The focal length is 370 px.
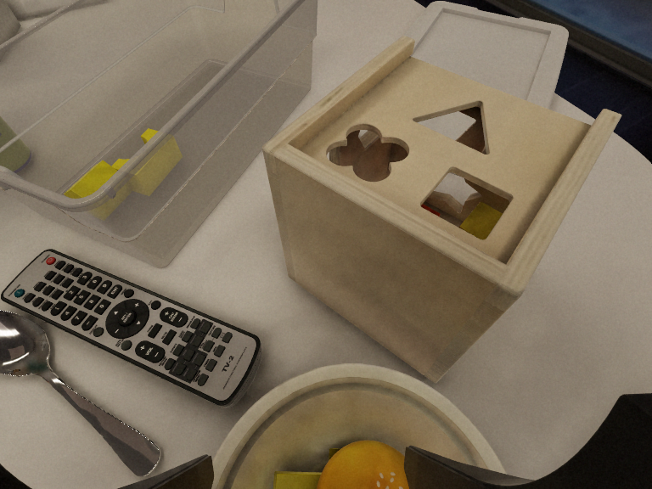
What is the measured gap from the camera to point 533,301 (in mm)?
295

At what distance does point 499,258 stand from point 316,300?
0.163m

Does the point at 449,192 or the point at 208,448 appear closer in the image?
the point at 208,448

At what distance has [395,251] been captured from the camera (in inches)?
7.02

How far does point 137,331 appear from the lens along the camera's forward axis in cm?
26.1

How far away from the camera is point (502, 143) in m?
0.207

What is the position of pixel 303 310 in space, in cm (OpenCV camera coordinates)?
(-1.8, 5.2, 29.3)

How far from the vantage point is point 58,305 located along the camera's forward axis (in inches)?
10.75

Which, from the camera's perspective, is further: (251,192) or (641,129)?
(641,129)

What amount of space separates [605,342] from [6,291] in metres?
0.455

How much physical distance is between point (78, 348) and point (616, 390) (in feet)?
1.283

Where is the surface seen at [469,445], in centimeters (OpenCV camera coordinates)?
(7.4, 10.3, 19.0)

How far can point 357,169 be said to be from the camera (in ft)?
0.934

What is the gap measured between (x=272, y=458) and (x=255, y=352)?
0.215ft

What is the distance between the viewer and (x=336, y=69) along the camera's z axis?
478 millimetres

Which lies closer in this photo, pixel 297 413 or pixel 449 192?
pixel 297 413

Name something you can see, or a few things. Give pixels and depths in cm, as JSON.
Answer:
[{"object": "silver spoon", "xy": [19, 334], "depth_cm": 27.8}, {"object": "remote control", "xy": [157, 338], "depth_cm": 26.0}, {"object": "wooden shape sorter cube", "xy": [338, 211], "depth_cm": 18.7}]

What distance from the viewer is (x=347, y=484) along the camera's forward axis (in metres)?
0.197
